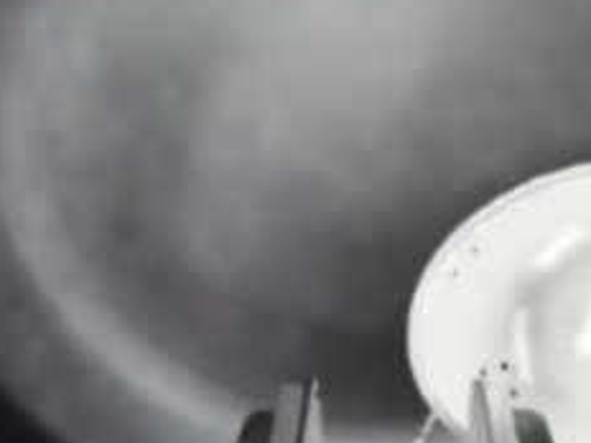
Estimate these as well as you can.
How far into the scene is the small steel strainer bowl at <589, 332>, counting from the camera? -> Roughly 20.7 centimeters.
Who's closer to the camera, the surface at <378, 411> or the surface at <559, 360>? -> The surface at <559, 360>.
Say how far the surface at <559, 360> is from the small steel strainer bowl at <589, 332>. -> Roughly 1.2 centimeters.
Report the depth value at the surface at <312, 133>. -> Roughly 19.7 centimeters.
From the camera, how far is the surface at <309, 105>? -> Roughly 19.3 centimeters.
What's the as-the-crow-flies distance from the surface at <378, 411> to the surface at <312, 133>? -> Roughly 10.0 centimeters.
